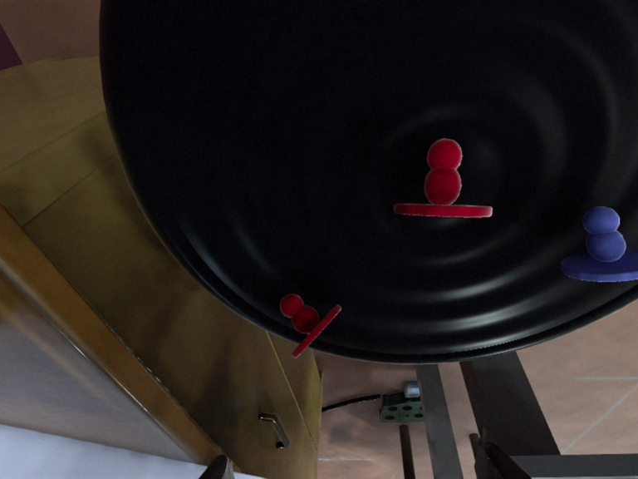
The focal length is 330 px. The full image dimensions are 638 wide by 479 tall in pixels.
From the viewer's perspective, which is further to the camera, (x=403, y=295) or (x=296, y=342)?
(x=296, y=342)

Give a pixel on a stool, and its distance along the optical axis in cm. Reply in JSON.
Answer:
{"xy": [407, 461], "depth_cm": 98.9}

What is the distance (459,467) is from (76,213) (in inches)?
30.19

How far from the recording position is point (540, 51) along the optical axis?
12.4 cm

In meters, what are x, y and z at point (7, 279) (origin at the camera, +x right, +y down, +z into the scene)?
(-0.105, 0.014, 0.121)

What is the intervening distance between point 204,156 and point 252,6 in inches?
2.64

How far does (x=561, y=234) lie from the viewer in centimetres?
17.7

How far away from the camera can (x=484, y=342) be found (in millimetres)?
234

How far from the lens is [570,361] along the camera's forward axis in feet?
2.57

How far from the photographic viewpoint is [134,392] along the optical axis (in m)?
0.17

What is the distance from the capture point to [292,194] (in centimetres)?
17.4

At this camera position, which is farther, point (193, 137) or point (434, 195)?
point (193, 137)

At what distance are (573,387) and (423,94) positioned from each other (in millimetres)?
1091

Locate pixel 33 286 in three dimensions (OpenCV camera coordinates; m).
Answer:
(-0.102, 0.017, 0.127)

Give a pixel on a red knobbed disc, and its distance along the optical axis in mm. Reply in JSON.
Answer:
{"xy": [437, 192], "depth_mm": 131}

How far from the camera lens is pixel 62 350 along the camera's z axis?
148 mm

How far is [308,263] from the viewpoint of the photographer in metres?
0.20

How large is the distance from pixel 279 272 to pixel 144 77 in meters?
0.12

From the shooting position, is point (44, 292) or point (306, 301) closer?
point (44, 292)
